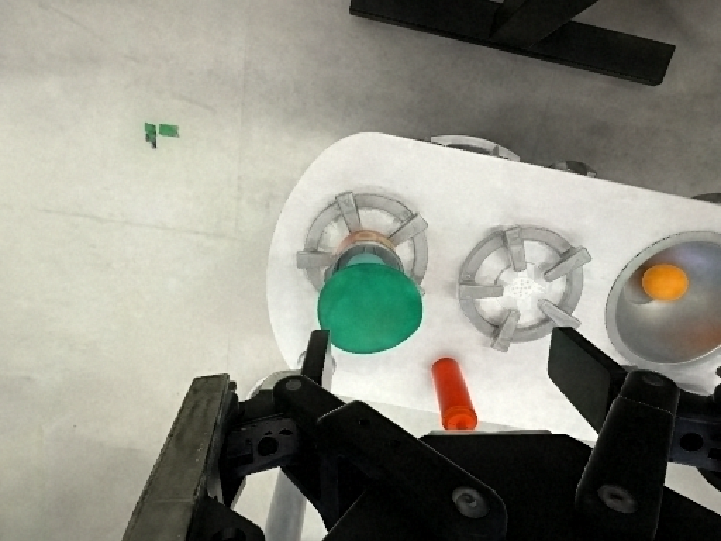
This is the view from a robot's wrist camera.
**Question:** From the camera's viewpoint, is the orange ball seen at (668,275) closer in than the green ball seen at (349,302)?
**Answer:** no

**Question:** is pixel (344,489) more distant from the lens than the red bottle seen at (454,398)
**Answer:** no

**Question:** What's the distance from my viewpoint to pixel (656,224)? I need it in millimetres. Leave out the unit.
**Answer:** 417

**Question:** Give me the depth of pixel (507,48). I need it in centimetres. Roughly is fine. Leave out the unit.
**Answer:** 74

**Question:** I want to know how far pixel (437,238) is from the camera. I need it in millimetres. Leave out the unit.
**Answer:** 423

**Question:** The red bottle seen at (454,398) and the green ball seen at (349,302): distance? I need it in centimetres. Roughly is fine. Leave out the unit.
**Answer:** 21

